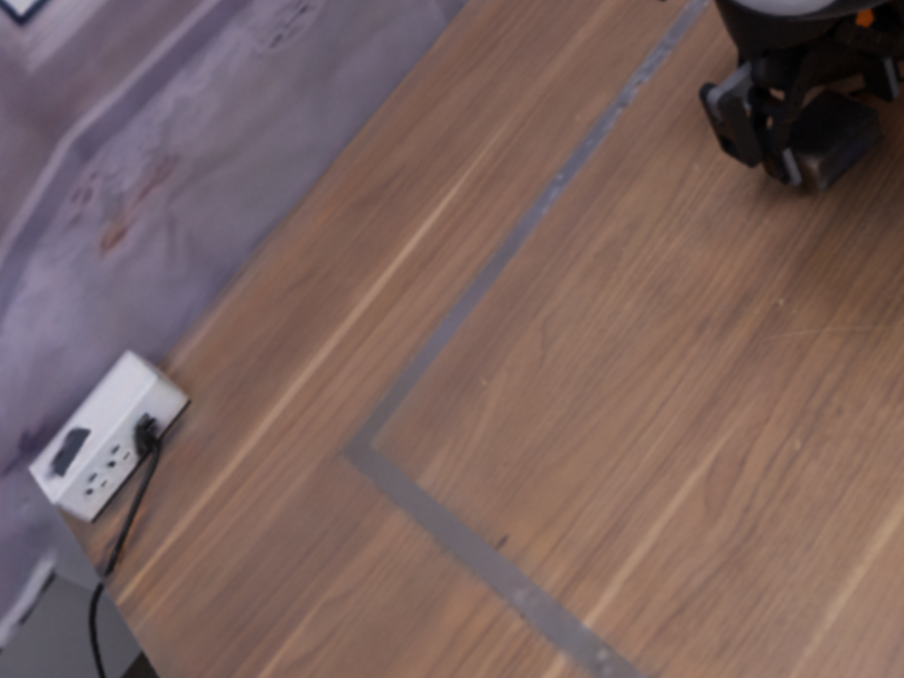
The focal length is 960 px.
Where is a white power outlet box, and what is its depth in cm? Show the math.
Location: (109, 443)
Edges: (54, 503), (163, 372)
Apparent span = √((163 − 54)² + (503 − 372)²) = 170 px
Actual span ≈ 14.2 cm
Depth = focal length × actual span ÷ apparent span = 960 × 14.2 ÷ 170 = 80.2 cm
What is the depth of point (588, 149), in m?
0.786
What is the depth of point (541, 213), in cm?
77.3
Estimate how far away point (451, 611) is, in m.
0.613
